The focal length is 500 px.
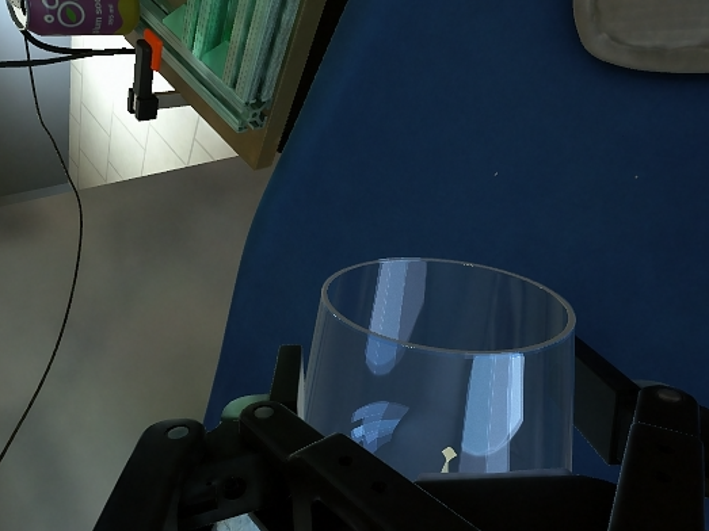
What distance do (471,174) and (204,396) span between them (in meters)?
0.729

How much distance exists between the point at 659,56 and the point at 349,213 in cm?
19.8

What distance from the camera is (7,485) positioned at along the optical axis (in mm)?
664

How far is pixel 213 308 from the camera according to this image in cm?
99.2

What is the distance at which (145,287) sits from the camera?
3.138 feet

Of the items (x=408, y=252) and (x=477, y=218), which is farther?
(x=408, y=252)

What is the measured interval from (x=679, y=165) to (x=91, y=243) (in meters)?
1.004

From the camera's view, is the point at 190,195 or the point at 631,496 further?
the point at 190,195

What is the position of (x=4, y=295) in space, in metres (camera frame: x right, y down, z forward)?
(-0.605, 0.053, 0.829)

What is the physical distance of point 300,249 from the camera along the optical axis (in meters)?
0.397

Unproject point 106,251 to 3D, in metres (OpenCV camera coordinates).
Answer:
(-0.498, -0.029, 0.972)

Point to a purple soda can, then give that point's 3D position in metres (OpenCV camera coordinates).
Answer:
(118,10), at (-0.250, -0.270, 0.511)

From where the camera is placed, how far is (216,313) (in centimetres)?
98.7

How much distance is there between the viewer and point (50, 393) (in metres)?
0.762

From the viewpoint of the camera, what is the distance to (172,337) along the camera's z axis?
0.912 m

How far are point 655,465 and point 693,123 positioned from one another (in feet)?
0.570

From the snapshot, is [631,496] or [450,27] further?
[450,27]

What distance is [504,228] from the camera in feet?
0.906
